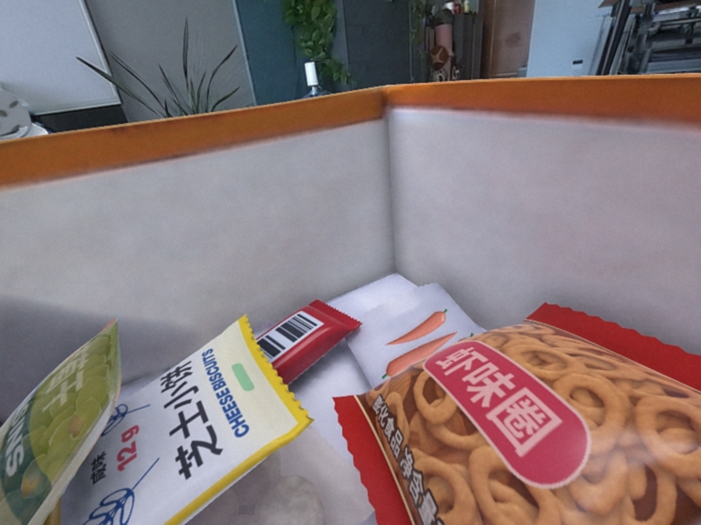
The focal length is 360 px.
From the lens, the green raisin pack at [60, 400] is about 8.6 cm away.
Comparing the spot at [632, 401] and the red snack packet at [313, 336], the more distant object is the red snack packet at [313, 336].
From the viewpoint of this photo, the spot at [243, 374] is 11.8 cm away.
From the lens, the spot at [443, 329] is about 15.5 cm away.
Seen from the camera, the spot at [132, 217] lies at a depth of 14.2 cm.
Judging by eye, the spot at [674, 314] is 10.3 cm from the camera.
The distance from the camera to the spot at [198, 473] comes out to 9.1 cm.
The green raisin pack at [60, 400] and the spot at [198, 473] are 3.7 cm apart.
